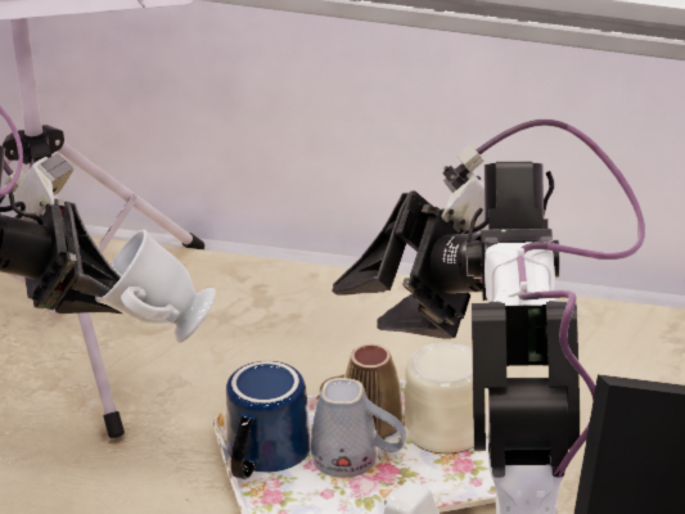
- What's the range from the camera to the grey blue patterned mug at (347, 434), in m?
- approximately 3.02 meters
- Could you estimate how far point (62, 451) is from the camera, in m?
- approximately 3.11 meters
- Give an estimate of the distance between the grey blue patterned mug at (347, 434) and point (285, 415). Report lengths in m.
- approximately 0.07 meters
- How far is it from point (62, 451) over to point (542, 161), in m?
- approximately 0.63 meters
